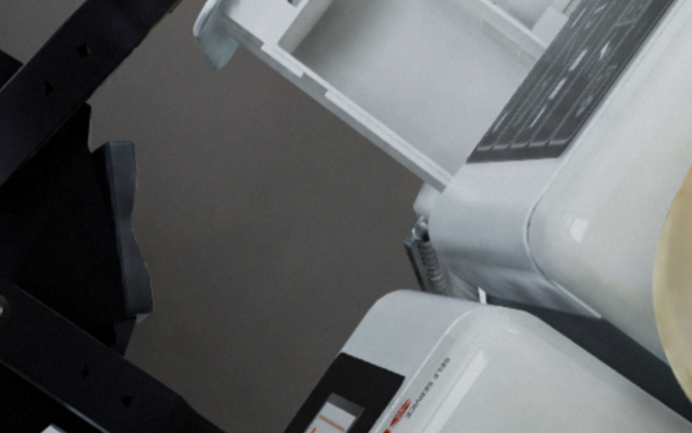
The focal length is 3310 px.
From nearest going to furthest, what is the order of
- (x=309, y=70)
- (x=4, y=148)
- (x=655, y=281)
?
(x=4, y=148), (x=655, y=281), (x=309, y=70)

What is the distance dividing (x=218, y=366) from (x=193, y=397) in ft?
0.078

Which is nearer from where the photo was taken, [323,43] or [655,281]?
[655,281]

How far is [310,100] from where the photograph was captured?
2.010m

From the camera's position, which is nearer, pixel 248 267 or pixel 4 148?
pixel 4 148

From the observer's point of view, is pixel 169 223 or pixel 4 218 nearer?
pixel 4 218

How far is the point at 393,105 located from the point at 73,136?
0.617m

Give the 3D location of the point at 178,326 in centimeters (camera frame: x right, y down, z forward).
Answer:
(-10.1, 6.6, 200.0)

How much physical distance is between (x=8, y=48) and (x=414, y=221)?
27.0 cm

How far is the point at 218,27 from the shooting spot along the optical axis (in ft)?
3.848

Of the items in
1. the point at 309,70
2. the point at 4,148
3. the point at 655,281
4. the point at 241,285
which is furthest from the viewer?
the point at 241,285

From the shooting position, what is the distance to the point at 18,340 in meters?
0.557

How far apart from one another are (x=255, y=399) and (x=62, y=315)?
1.429 m

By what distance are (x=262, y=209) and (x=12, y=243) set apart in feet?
4.719

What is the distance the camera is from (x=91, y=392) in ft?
1.833

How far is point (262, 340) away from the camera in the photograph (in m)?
1.996

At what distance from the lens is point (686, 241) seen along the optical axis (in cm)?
73.0

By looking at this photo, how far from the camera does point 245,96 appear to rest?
6.601 ft

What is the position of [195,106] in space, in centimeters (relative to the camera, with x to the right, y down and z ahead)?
(-9.2, -6.7, 201.3)

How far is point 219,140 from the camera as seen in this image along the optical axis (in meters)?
2.010

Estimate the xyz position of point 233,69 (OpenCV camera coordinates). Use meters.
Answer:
(-0.068, -0.089, 2.014)

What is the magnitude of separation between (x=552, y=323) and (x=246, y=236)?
3.214 feet

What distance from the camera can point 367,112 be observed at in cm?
113.6
